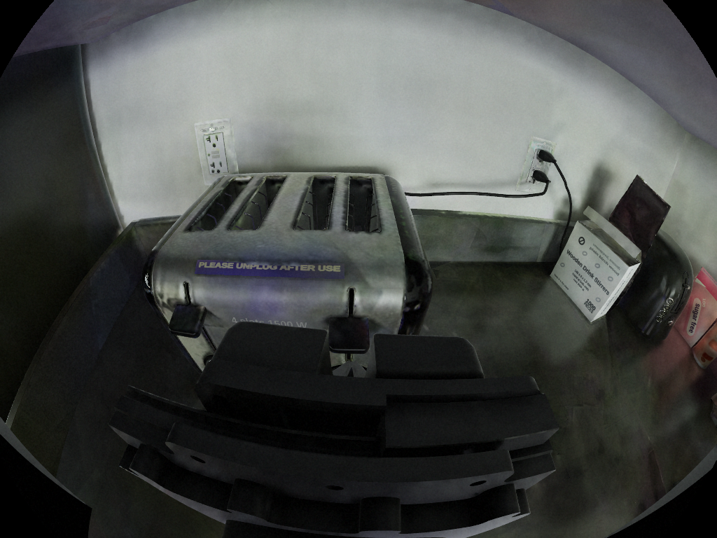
- Find the distance between the outlet at (525, 183) and the camera. Use m. Just the number.
= 0.440
- Checking: how far is the white cardboard box at (595, 283) from my camera right now in m? Just the number.
= 0.392
- depth from camera for pixel (411, 286)
Use m. Just the number.
= 0.215
- What distance separates pixel (648, 245) from the camera in m? Just the number.
= 0.316
- depth from camera for pixel (533, 157)
Use m. Just the number.
= 0.405
- What is the true 3D distance from the outlet at (525, 183) to the white cardboard box at (595, 283) in m? Just the number.
= 0.233
- In this picture, how far from the camera is pixel (454, 161) in m? Just the number.
= 0.420
- What's the range from the camera to pixel (593, 248) in m? Just the number.
= 0.390
